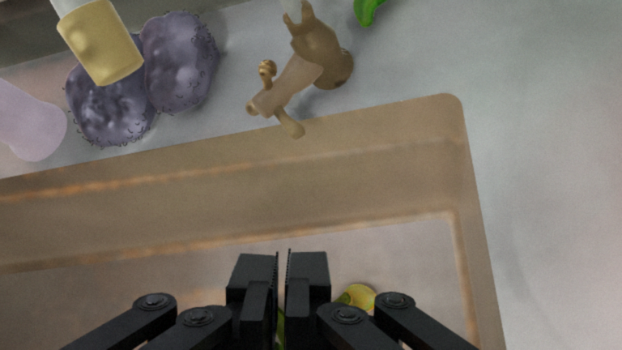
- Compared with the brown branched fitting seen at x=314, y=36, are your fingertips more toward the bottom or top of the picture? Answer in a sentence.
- The fingertips are nearer the bottom of the picture than the brown branched fitting seen at x=314, y=36.
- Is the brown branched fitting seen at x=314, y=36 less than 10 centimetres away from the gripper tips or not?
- no
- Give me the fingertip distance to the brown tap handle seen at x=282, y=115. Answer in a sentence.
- The distance from the fingertips to the brown tap handle seen at x=282, y=115 is 17.9 centimetres.
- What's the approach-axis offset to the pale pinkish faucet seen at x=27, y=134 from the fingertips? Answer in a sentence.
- Ignoring sideways offset, the pale pinkish faucet seen at x=27, y=134 is ahead of the fingertips along the approach axis by 24.1 centimetres.
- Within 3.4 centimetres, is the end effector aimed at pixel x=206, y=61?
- no
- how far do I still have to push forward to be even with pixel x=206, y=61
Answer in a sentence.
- Moving straight along its axis, the tool tip reaches the level of pixel x=206, y=61 after 23.4 centimetres.
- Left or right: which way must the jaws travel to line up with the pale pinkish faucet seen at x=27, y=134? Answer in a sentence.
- To grasp the pale pinkish faucet seen at x=27, y=134, the jaws have to slide left.
